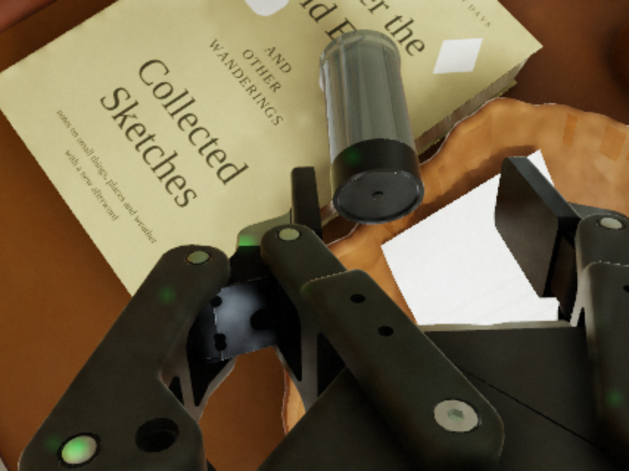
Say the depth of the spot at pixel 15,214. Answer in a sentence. From where the picture was taken, the spot at pixel 15,214 is about 277mm away.
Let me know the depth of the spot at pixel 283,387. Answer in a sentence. The camera is separated from the spot at pixel 283,387 by 261mm.
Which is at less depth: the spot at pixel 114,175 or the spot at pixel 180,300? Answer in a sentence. Between the spot at pixel 180,300 and the spot at pixel 114,175, the nearer to the camera turns out to be the spot at pixel 180,300.
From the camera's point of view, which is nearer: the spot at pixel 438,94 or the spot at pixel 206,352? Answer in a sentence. Between the spot at pixel 438,94 and the spot at pixel 206,352, the one closer to the camera is the spot at pixel 206,352.
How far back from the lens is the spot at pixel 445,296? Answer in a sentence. The spot at pixel 445,296 is at a depth of 241mm.
